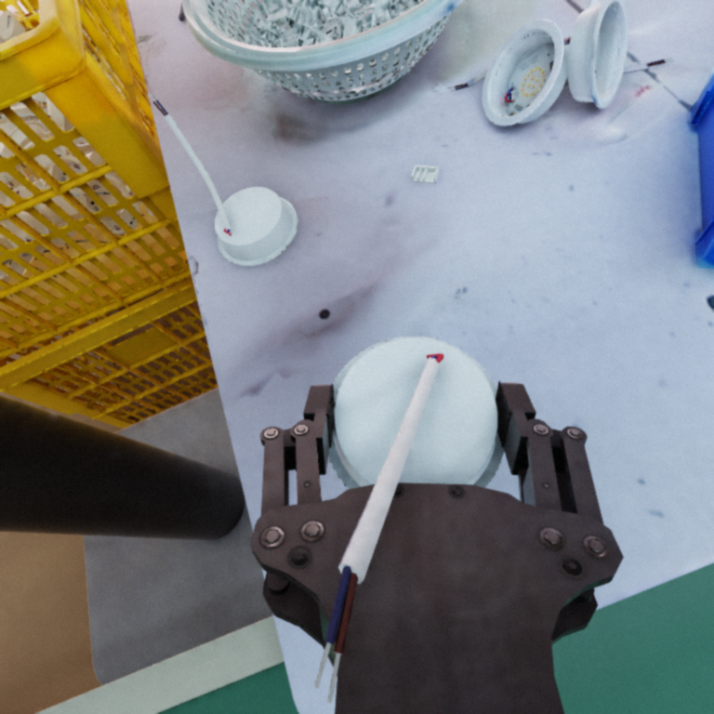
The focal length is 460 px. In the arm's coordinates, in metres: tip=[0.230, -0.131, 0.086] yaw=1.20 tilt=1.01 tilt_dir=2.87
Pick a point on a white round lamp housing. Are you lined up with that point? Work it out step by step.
White round lamp housing: at (250, 216)
Going straight down, the gripper lands at: (434, 456)
Offset right in the picture ~ -0.138 m
Offset up in the picture ~ 0.194 m
Picture right, in the arm's axes = (cos(yaw), sin(yaw)) = (cos(1.20), sin(1.20)) = (0.362, 0.932)
Picture up, in the arm's axes = (-sin(yaw), cos(yaw)) = (-0.932, 0.362)
Move = offset right * picture right + offset up * picture up = -0.138 * (0.362, 0.932) + 0.194 * (-0.932, 0.362) = (-0.231, -0.058) m
Goal = tip + move = (0.230, -0.131) + (-0.231, -0.058) = (-0.001, -0.189) m
Length of the move = sqrt((-0.231)**2 + (-0.058)**2) = 0.238 m
Lined up (within 0.02 m)? 0.238 >= 0.02, so no
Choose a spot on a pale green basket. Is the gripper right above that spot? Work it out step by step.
Pale green basket: at (218, 42)
Going straight down, the gripper lands at: (434, 456)
Offset right in the picture ~ -0.142 m
Offset up in the picture ~ 0.303 m
Picture right, in the arm's axes = (cos(yaw), sin(yaw)) = (cos(1.20), sin(1.20)) = (0.362, 0.932)
Picture up, in the arm's axes = (-sin(yaw), cos(yaw)) = (-0.932, 0.362)
Move = offset right * picture right + offset up * picture up = -0.142 * (0.362, 0.932) + 0.303 * (-0.932, 0.362) = (-0.334, -0.023) m
Goal = tip + move = (0.230, -0.131) + (-0.334, -0.023) = (-0.104, -0.154) m
Length of the move = sqrt((-0.334)**2 + (-0.023)**2) = 0.335 m
Lined up (within 0.02 m)? 0.335 >= 0.02, so no
